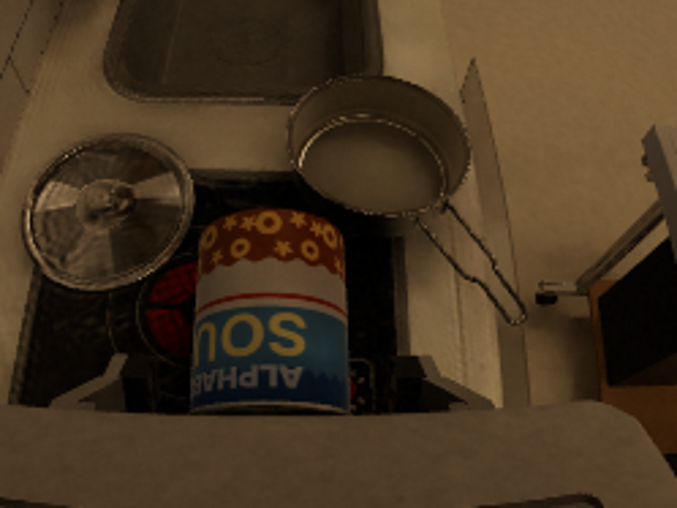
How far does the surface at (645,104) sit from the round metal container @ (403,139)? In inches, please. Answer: Approximately 49.2 inches.
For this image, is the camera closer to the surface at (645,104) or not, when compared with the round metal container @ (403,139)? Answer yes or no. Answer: No.
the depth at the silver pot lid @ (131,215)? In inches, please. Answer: It's about 11.6 inches away.
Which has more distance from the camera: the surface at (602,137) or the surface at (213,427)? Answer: That would be the surface at (602,137).
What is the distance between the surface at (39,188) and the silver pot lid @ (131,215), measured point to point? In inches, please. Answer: Approximately 2.4 inches.
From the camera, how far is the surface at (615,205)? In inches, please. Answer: Somewhere near 46.1 inches.
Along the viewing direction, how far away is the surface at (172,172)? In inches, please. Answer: Approximately 12.4 inches.
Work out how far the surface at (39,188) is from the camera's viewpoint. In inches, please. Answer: Close to 11.8 inches.
